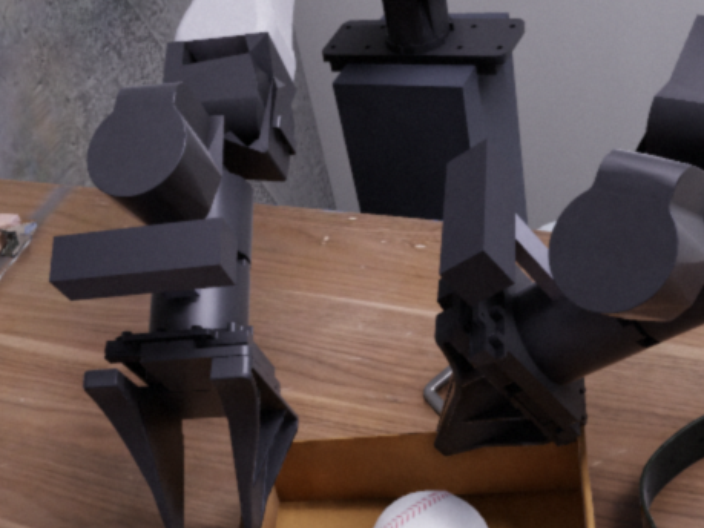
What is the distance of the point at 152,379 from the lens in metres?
0.590

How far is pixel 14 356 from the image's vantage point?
35.05 inches

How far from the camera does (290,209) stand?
97.8 cm

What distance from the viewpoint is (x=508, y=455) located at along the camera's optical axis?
66.4cm

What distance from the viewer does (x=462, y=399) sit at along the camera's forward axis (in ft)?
2.051

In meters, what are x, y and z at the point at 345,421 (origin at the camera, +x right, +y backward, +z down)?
(-0.004, -0.762, 0.112)

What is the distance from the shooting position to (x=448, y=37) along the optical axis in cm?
113.7

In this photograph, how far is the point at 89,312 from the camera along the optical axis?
91.8 centimetres

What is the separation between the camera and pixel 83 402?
828mm

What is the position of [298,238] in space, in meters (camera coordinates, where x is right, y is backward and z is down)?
(-0.048, -0.942, -0.021)

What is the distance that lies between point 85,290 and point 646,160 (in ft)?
0.882

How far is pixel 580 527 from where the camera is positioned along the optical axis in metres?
0.655

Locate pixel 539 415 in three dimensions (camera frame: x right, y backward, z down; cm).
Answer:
(10.0, -59.1, 8.3)
